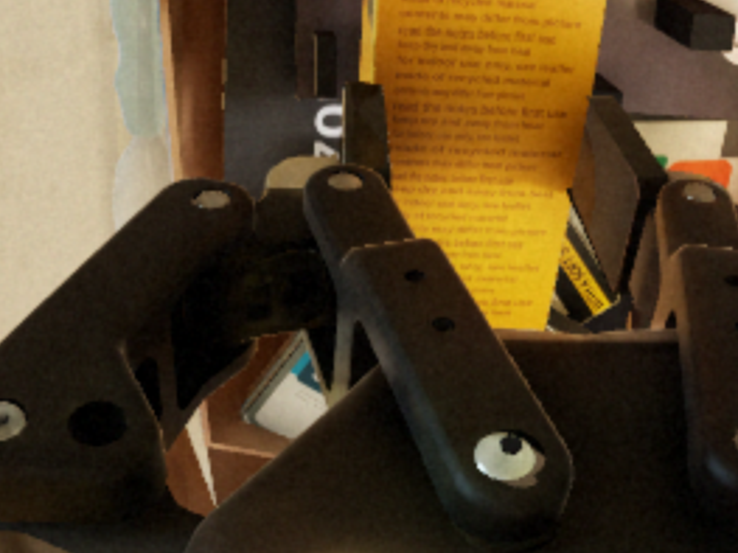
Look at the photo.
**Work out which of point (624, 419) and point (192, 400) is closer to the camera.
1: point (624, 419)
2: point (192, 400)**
1

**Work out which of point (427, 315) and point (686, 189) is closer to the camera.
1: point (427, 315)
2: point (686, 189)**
1

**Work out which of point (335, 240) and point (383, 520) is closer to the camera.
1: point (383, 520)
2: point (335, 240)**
1

